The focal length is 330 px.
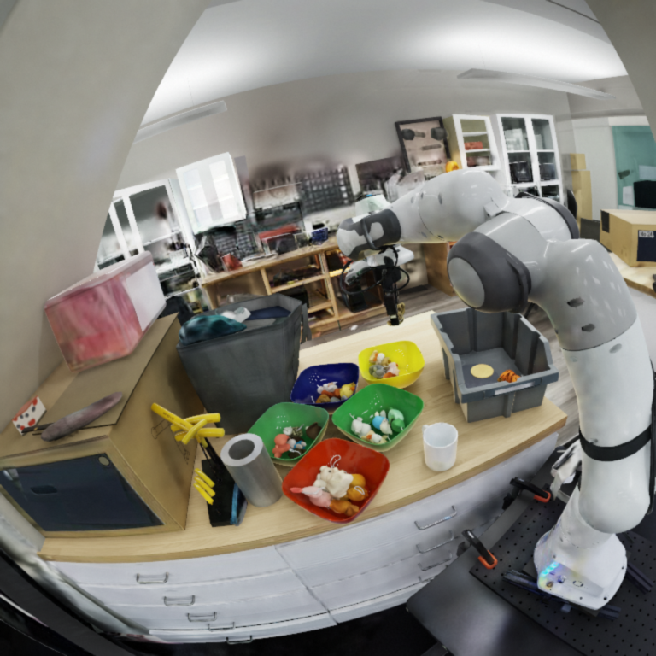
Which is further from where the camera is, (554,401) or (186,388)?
(554,401)

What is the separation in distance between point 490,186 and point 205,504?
0.896 metres

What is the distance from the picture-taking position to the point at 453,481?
656 millimetres

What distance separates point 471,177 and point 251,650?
1.728 meters

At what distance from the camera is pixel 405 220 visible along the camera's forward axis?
513 millimetres

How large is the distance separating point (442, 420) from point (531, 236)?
23.97 inches

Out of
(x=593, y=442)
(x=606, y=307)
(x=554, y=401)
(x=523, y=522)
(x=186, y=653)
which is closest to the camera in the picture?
(x=606, y=307)

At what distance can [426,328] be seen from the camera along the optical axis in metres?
1.283

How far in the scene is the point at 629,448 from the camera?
9.29 inches

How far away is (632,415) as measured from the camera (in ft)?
0.802

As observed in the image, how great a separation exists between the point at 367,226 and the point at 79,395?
81.2 cm

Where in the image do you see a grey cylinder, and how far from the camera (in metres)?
(245, 455), 0.713 metres

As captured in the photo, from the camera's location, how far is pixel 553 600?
1.231 ft

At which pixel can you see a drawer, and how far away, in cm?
[102, 591], 63.5 cm

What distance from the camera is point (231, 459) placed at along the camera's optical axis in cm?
64.3

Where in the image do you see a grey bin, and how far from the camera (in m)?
(458, 338), 1.016 m

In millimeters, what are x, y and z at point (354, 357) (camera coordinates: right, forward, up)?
(96, 1214, -109)

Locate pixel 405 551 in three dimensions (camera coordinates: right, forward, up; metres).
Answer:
(0.214, 0.750, -0.619)

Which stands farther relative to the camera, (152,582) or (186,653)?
(186,653)

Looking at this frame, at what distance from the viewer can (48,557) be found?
543 mm
